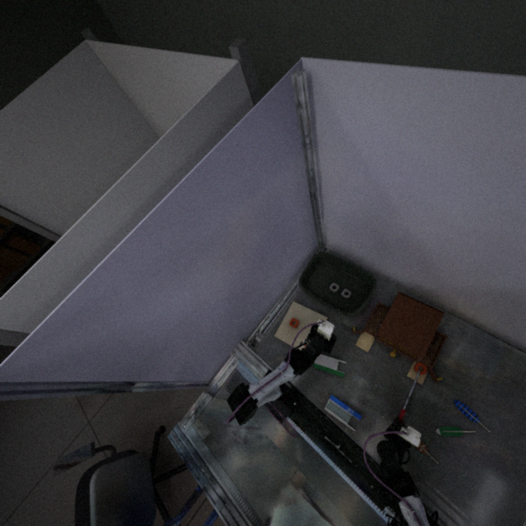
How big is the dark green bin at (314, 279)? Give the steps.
True size ≈ 35.0 cm
Opposite edges: (305, 268), (369, 300)
Size in the image = √((369 − 305)² + (300 − 268)²) = 72 px
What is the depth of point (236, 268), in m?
0.938
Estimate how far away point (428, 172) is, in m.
0.669
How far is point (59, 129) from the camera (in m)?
1.414
